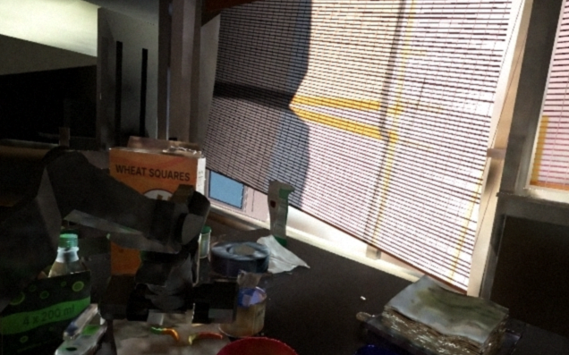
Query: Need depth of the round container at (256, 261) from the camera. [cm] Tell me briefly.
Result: About 85.8 centimeters.
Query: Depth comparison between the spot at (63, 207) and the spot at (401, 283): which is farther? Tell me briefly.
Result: The spot at (401, 283), I'd say.
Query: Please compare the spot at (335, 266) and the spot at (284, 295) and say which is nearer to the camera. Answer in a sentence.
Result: The nearer one is the spot at (284, 295).
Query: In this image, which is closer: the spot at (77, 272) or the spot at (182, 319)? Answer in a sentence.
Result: The closer one is the spot at (77, 272).
